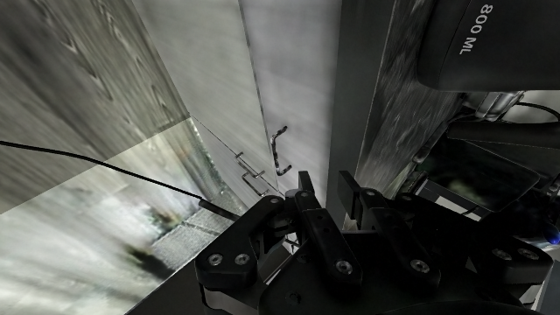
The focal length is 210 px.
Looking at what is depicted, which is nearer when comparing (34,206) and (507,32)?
(507,32)

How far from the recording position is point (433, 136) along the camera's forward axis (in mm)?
505

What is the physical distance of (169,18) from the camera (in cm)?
46.0

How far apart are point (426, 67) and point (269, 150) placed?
30.3 centimetres

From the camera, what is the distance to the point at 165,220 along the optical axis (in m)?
1.206

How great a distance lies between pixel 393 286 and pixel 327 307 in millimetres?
24

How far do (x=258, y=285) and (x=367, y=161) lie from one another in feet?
0.732

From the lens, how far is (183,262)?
149.7cm

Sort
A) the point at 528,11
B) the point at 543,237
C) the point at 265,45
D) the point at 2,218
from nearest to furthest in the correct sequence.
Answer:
the point at 528,11
the point at 265,45
the point at 543,237
the point at 2,218

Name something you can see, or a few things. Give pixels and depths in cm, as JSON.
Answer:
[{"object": "door", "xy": [230, 93], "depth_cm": 43.1}]

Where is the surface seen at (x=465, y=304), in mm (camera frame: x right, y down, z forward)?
(33, 26, 38)

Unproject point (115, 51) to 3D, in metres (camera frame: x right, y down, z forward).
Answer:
(-0.546, -0.354, 0.705)

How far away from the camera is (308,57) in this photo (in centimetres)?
22.6

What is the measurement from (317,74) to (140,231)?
50.55 inches

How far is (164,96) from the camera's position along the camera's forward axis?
0.876 meters

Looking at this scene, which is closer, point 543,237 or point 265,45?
point 265,45

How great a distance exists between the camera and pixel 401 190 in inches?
23.68

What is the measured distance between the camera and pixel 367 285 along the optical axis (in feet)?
0.233
